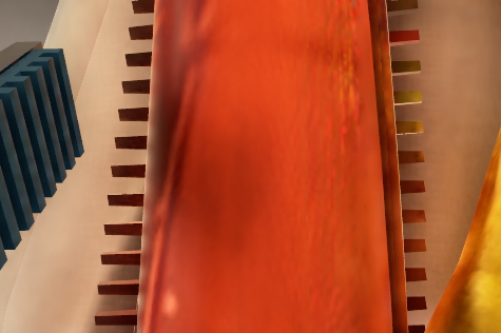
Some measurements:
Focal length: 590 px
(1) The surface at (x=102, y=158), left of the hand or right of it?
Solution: left
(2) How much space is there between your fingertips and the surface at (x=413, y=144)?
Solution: 4 centimetres
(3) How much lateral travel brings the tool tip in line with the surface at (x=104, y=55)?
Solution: 4 centimetres left
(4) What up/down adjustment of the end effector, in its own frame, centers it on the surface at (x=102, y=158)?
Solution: 2 centimetres down
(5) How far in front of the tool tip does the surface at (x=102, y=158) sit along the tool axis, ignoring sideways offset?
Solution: 2 centimetres
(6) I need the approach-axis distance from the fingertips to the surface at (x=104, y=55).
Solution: 3 centimetres
